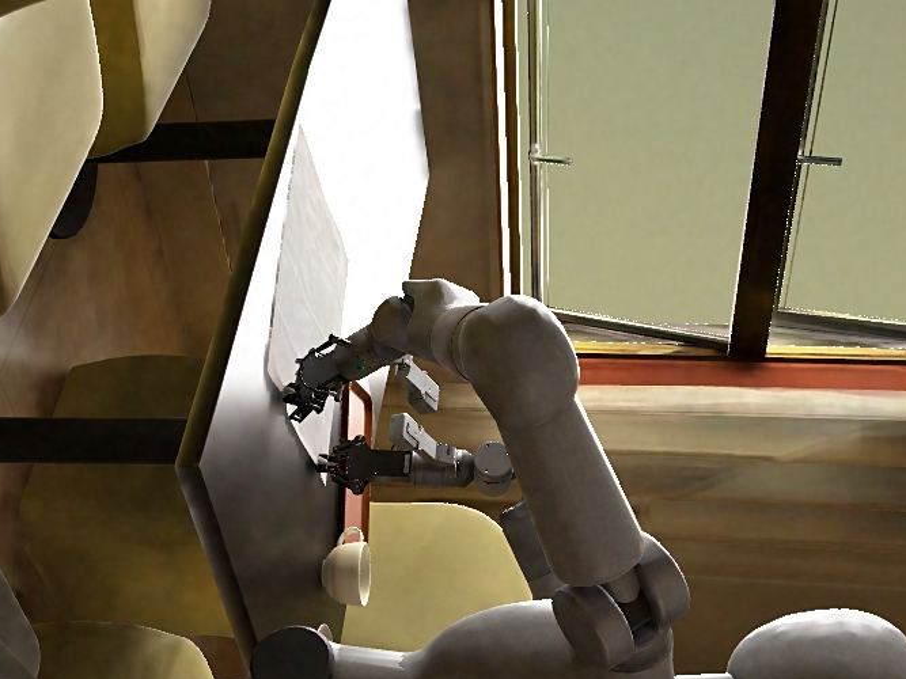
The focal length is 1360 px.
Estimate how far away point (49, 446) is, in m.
2.166
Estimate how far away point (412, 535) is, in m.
3.024
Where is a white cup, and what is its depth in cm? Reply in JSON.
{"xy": [348, 576], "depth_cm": 212.2}
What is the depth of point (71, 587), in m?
2.825
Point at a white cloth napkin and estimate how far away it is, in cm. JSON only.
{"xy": [309, 230], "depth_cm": 205.7}
